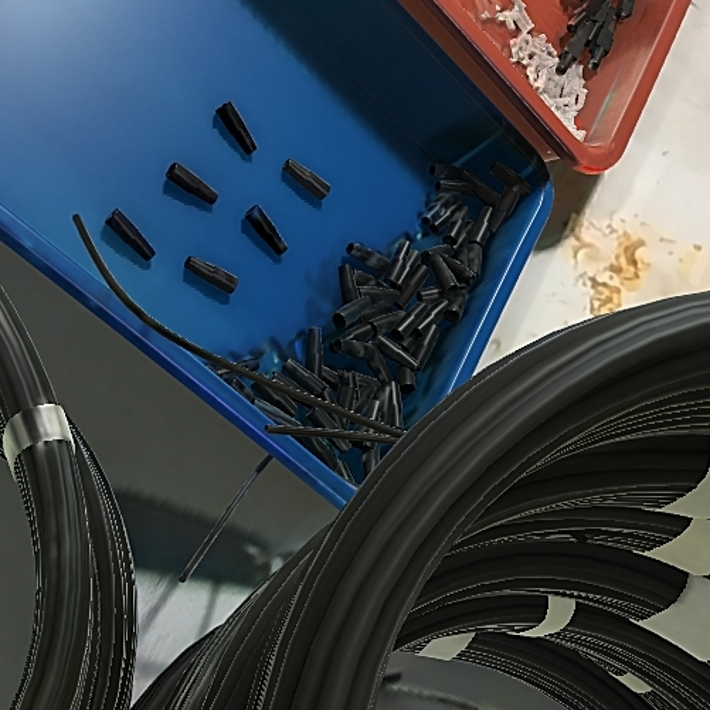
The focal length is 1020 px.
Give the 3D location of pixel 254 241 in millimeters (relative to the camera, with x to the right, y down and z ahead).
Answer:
(-47, -51, 478)

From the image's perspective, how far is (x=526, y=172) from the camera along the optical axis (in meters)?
0.550

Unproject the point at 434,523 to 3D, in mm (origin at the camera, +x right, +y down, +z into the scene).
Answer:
(14, 30, 180)

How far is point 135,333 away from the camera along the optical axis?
391mm

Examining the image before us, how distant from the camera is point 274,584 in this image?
0.229 meters

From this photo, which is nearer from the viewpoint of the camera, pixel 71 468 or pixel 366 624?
pixel 366 624

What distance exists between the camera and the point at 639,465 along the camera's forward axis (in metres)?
0.255

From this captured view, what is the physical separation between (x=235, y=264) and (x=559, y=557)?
215mm

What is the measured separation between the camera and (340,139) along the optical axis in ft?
1.713

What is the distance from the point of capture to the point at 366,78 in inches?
21.08

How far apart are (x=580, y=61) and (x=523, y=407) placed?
0.490 m

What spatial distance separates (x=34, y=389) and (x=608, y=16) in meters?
0.467

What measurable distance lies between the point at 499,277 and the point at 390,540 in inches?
13.88

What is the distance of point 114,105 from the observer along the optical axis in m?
0.449

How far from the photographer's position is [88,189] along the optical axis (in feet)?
1.421

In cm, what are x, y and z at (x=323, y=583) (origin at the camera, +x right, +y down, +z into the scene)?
(-0.5, 4.0, 17.6)

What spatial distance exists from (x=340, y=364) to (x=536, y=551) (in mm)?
191

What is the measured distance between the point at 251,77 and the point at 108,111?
0.080 metres

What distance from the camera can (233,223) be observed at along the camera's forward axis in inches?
18.62
